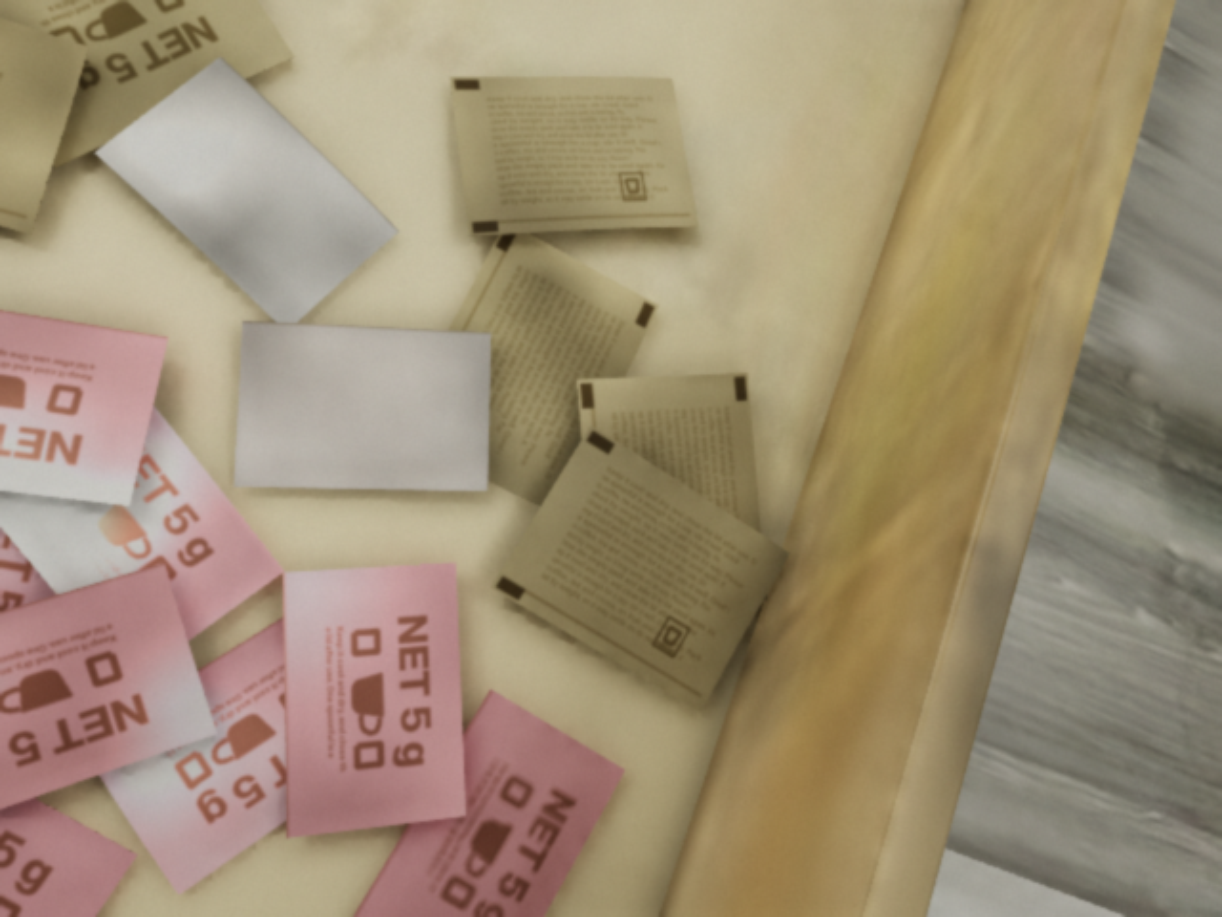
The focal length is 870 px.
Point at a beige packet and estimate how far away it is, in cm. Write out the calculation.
Location: (705, 579)
Edges: (540, 506), (746, 628)
Size in the image = √((746 - 540)² + (628 - 506)²) = 239 px
Real size ≈ 6.2 cm
Distance from the camera = focal length × real size / size in the image = 870 × 6.2 / 239 = 22.6 cm
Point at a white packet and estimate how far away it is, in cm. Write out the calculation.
Location: (407, 398)
Edges: (238, 403), (488, 409)
Size in the image = √((488 - 238)² + (409 - 403)²) = 250 px
Real size ≈ 5.8 cm
Distance from the camera = focal length × real size / size in the image = 870 × 5.8 / 250 = 20.2 cm
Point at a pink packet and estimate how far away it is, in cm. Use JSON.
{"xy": [188, 820], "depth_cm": 18.9}
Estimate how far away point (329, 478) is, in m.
0.20
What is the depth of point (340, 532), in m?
0.21
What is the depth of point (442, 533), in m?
0.21
